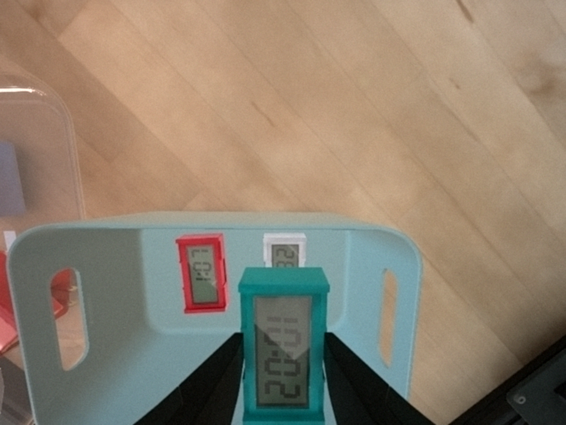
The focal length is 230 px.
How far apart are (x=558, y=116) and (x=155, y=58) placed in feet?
1.070

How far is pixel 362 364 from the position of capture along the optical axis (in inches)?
2.86

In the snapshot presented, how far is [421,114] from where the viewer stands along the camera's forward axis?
7.22 inches

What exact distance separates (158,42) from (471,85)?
0.247 metres

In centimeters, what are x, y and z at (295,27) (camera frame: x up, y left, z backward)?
(14.0, -1.0, -17.2)

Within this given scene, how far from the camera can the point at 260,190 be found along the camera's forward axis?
0.190 m

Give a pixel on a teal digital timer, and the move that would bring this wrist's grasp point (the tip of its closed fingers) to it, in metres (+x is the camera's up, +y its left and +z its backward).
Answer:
[290, 311], offset (0.019, -0.003, 0.011)

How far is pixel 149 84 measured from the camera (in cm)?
17.6

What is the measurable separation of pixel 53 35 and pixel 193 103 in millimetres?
112

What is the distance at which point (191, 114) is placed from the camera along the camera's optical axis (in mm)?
180

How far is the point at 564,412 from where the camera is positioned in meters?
0.201

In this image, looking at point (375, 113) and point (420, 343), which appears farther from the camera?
point (420, 343)

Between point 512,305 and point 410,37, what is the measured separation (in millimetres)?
253

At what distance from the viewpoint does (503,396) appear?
0.712 ft

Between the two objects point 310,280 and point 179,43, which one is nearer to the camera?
point 310,280

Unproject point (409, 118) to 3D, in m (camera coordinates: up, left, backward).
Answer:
(0.076, -0.103, -0.184)

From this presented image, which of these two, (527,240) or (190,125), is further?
(527,240)

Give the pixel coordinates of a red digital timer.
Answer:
[202,254]

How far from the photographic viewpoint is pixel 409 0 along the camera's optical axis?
6.72 inches
